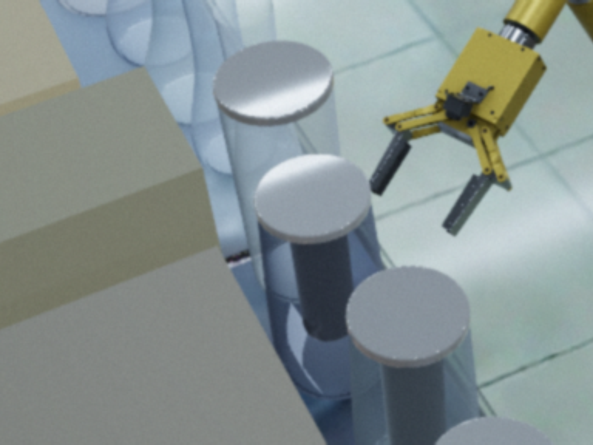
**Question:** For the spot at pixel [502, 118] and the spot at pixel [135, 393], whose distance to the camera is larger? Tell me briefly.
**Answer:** The spot at pixel [502, 118], I'd say.

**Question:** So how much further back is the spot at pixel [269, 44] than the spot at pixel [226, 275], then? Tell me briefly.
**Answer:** Around 0.183 metres, I think.

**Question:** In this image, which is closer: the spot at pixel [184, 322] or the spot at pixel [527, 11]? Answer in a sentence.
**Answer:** The spot at pixel [184, 322] sits closer.

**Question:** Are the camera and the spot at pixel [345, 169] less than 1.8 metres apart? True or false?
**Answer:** True

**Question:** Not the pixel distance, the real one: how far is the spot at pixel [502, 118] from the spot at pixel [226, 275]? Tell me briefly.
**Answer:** About 0.580 metres, straight-line.

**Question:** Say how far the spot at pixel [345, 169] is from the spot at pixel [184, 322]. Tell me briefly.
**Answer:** About 0.211 metres, straight-line.

